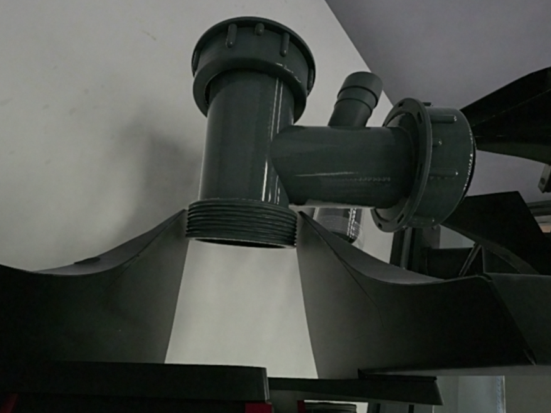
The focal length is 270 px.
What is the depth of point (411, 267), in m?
0.420
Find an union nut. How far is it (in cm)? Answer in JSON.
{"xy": [435, 132], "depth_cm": 11.3}
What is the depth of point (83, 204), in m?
0.174
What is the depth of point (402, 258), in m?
0.423
